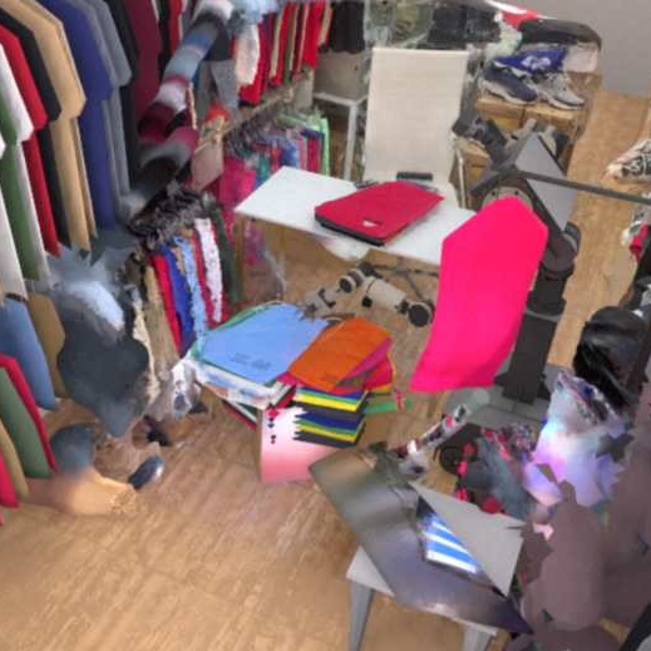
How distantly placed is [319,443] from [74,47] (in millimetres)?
1509

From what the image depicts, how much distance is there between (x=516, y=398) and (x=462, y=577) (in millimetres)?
1026

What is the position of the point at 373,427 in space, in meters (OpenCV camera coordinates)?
(0.176, 0.374, 2.920)

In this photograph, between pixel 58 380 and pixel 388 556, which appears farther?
pixel 58 380

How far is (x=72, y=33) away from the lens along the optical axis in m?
2.08

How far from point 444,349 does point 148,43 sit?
4.309 ft

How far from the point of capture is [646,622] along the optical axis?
199.4 centimetres

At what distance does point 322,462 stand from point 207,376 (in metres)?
0.53

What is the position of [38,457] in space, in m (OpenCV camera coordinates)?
(-0.862, 0.396, 2.368)

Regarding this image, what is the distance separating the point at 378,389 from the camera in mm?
2864

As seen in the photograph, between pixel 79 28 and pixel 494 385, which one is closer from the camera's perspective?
pixel 79 28

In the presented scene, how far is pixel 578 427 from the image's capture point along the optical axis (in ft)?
7.30

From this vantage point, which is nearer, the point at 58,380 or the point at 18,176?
the point at 18,176

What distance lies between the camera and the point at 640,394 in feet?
7.61

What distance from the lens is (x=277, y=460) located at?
114.39 inches

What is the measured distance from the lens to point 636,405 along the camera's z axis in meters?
2.31

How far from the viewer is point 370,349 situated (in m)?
2.77
